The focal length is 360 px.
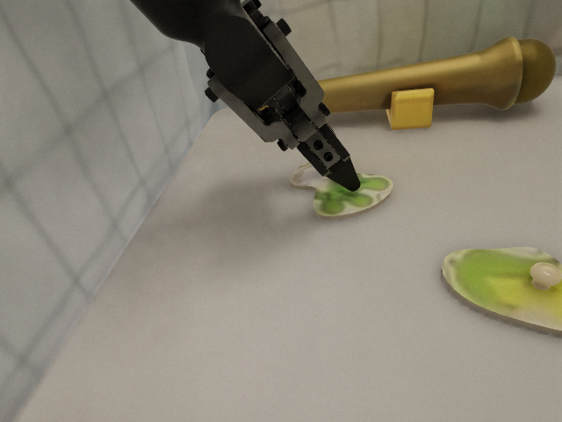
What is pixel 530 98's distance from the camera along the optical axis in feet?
0.917

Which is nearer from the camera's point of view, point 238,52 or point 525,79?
point 238,52

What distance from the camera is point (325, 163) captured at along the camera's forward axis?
0.203 m

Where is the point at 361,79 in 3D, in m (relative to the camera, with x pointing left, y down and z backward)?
(-0.068, -0.110, -0.299)

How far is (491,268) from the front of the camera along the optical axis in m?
0.176

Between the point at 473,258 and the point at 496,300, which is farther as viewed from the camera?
the point at 473,258

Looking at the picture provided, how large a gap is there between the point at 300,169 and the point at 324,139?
0.077 metres

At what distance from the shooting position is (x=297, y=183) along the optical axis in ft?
0.841

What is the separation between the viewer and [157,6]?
0.484 feet

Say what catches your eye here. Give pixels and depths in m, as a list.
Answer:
- gold toy microphone (500, 86): 0.274 m
- yellow holder (404, 112): 0.293 m

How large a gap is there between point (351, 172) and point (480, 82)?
0.482ft

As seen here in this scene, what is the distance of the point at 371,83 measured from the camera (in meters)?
0.296

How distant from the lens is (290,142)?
0.178m

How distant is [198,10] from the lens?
14.7 cm

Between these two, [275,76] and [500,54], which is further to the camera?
[500,54]

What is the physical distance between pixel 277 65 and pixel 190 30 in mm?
40

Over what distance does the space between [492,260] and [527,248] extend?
2.1cm

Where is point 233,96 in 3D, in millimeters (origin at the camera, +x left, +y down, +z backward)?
(21, -50, -154)
